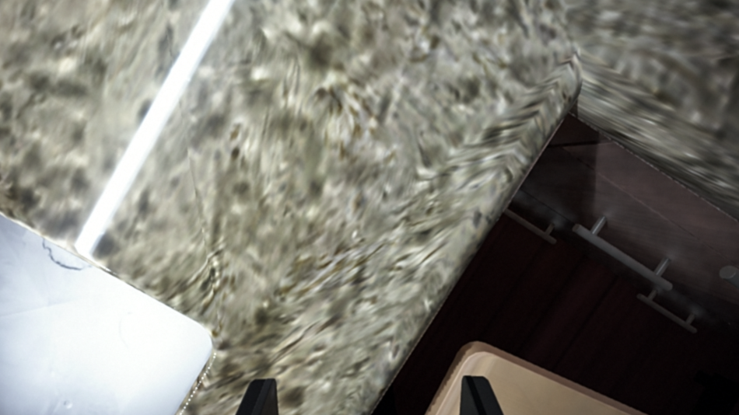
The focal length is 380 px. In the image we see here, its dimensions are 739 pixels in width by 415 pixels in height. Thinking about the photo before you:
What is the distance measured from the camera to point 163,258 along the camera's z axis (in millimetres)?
192

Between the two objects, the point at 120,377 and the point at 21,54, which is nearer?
the point at 21,54

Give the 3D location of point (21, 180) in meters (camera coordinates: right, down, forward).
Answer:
(-0.170, -0.013, 0.185)

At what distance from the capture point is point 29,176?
185 millimetres

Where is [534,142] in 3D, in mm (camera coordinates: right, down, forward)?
(84, -33, 192)

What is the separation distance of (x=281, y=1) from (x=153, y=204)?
117 millimetres

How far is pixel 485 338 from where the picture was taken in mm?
1122

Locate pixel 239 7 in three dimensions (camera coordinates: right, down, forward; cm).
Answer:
(-6.2, -9.5, 17.9)

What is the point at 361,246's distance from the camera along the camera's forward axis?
0.195 meters

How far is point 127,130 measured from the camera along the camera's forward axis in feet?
0.603

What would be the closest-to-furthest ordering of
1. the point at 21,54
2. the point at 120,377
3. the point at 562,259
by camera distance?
the point at 21,54, the point at 120,377, the point at 562,259

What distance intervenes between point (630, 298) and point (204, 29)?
1326 millimetres

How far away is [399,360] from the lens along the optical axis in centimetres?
20.5

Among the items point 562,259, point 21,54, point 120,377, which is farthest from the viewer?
point 562,259

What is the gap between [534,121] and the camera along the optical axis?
191 mm

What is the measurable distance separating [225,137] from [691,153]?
24.1cm

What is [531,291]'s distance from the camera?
3.642ft

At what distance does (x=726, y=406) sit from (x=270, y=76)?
59.57 inches

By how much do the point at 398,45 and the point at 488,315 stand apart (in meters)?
1.066

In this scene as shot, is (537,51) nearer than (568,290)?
Yes

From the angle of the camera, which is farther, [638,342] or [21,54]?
[638,342]

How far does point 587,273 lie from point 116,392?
1.161 meters

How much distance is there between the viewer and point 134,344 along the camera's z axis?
1.174ft
